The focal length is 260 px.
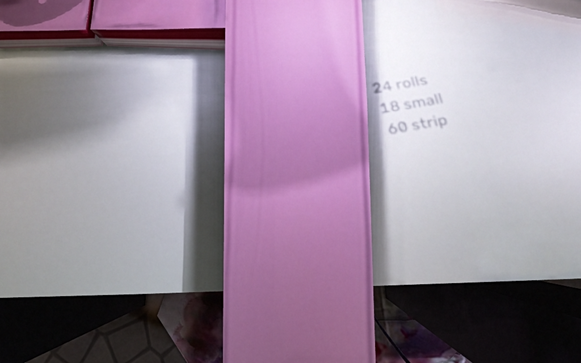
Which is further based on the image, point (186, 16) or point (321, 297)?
point (186, 16)

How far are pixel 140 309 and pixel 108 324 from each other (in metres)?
0.124

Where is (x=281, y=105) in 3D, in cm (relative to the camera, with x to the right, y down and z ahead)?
(-0.5, -3.7, 12.8)

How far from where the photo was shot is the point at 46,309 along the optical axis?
0.595 metres

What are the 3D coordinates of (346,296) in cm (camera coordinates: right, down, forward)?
(2.4, 4.9, 11.3)

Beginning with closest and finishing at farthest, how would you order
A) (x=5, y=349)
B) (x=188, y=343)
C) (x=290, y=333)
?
(x=290, y=333)
(x=5, y=349)
(x=188, y=343)

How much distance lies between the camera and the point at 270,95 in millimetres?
129

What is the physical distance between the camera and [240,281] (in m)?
0.114

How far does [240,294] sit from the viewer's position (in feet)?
0.370

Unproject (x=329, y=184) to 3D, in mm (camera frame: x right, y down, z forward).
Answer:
(18, 1, 121)

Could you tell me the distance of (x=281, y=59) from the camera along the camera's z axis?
0.132m

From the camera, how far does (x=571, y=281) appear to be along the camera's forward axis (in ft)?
3.118

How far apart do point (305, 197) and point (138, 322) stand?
113.3 cm

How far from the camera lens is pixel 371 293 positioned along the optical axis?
0.372 ft

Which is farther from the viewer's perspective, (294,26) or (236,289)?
(294,26)

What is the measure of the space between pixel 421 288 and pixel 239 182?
2.318ft

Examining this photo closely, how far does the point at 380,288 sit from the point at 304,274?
0.974 meters

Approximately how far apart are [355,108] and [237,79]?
0.060 meters

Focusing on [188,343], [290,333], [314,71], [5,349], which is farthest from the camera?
[188,343]

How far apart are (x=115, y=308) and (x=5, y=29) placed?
91.0cm

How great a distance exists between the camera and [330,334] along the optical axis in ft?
0.361

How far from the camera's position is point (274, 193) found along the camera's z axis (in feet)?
0.395

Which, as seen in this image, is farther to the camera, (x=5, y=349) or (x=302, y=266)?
(x=5, y=349)
